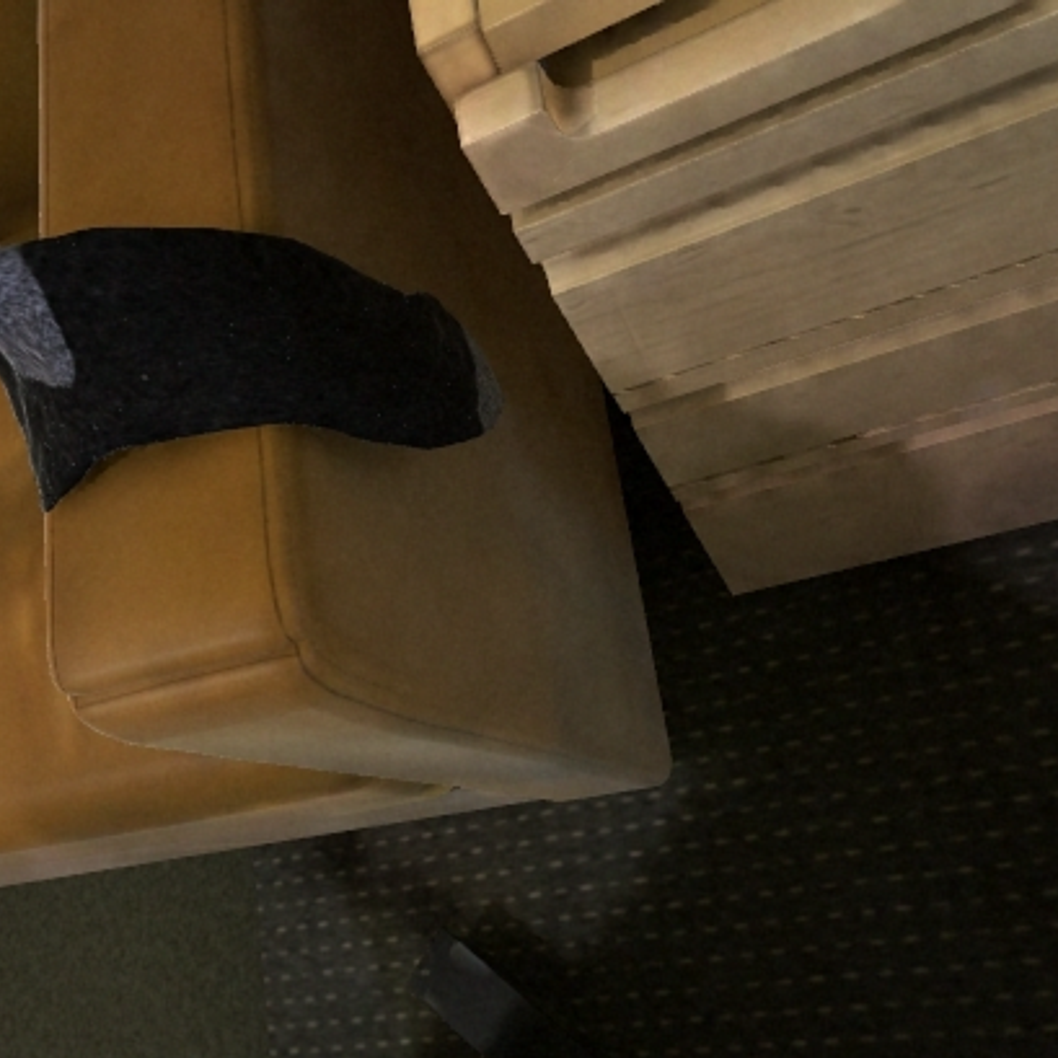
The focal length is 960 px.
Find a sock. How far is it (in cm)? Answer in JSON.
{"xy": [153, 303], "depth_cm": 29.6}
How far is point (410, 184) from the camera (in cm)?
50.3
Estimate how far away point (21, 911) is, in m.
1.241
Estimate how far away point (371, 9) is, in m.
0.509
